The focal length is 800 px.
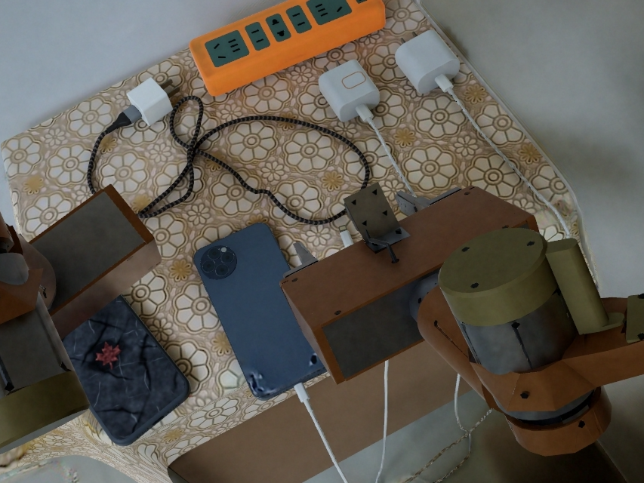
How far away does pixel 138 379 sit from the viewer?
2.072 ft

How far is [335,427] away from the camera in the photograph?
36.11 inches

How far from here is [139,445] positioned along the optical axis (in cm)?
65.3

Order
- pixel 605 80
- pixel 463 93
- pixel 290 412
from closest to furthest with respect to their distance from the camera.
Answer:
pixel 605 80 < pixel 463 93 < pixel 290 412

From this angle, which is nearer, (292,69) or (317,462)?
(292,69)

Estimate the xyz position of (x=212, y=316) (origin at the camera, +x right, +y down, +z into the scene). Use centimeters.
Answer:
(-9.1, 6.3, 66.3)

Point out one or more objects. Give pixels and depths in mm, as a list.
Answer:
- small white adapter (149,100): 737 mm
- orange power strip (263,32): 762 mm
- white charger (339,87): 724 mm
- white cable (470,118): 713 mm
- black braided cable (248,187): 700 mm

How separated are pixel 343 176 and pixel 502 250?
15.00 inches

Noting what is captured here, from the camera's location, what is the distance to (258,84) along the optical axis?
0.769 metres

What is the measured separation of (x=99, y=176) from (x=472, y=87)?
0.355m

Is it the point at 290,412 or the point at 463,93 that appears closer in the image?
the point at 463,93

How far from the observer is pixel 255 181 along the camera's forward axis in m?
0.719

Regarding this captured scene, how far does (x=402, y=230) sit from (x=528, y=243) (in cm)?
20.9

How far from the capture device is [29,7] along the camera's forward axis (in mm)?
696

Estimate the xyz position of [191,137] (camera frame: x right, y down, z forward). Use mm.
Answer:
(-123, -98, 748)

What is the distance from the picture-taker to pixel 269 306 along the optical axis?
25.72 inches

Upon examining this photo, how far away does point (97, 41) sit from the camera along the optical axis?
2.501 ft
